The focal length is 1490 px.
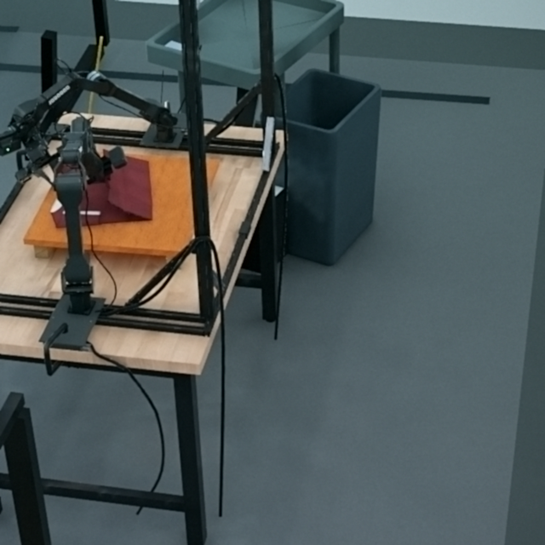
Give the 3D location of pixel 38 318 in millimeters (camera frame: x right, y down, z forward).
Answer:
(-643, 128, 4108)

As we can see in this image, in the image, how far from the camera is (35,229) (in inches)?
170.15

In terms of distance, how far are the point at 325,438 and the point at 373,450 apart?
0.160 metres

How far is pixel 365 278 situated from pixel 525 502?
1237 mm

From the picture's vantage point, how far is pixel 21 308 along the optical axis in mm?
4117

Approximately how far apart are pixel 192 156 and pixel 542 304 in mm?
1992

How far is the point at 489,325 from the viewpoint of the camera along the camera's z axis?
206.17 inches

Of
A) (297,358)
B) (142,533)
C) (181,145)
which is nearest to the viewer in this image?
(142,533)

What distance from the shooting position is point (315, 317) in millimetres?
5301

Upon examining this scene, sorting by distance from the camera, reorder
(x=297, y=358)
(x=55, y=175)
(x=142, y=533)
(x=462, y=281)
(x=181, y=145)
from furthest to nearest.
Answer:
(x=462, y=281) → (x=297, y=358) → (x=181, y=145) → (x=142, y=533) → (x=55, y=175)

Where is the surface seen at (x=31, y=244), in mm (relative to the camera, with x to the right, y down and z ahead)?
(-694, -80, 4293)

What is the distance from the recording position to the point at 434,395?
4.944 metres

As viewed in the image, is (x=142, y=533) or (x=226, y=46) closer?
(x=142, y=533)

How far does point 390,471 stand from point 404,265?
1.101 meters

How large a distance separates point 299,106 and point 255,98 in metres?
0.400

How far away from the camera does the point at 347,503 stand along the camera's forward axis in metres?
4.550

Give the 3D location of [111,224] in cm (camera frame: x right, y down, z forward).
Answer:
(-46.8, -14.0, 433.3)

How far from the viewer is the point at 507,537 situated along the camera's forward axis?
4.419 meters

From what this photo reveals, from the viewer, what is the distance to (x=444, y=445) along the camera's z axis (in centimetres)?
474.7

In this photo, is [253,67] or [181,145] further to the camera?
[253,67]

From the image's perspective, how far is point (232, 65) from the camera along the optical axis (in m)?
5.083

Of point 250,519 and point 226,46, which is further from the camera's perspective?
point 226,46

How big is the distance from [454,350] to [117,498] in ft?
4.533
